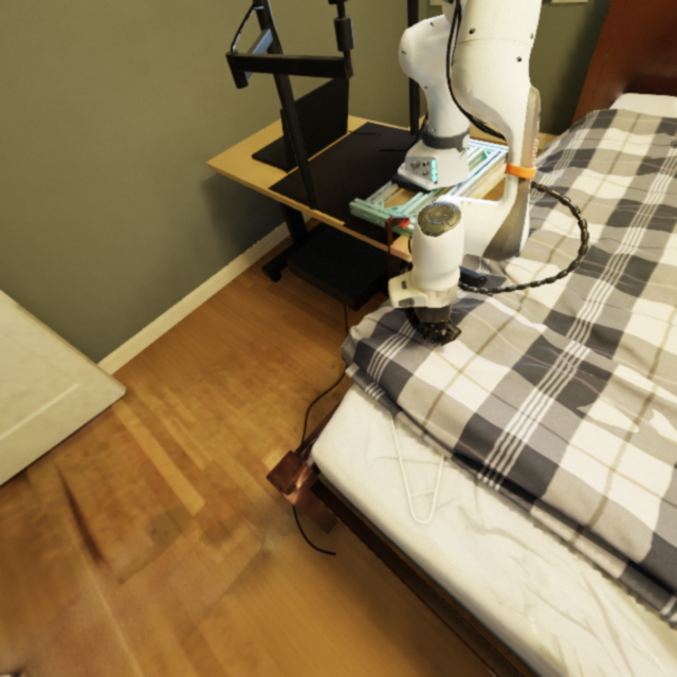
Query: Is the surface at (67, 214) nearer the camera than the surface at (400, 527) is? Answer yes or no.
Result: no
Query: Depth of the surface at (571, 167) from the viewer? Use feet. Digits only.
Result: 4.3
Query: What distance is the surface at (4, 494) from the camera at? Use feet. Digits only.
Result: 5.3
Query: Tell me the distance from the viewpoint to the surface at (28, 599). Use feet. Digits only.
Result: 4.4
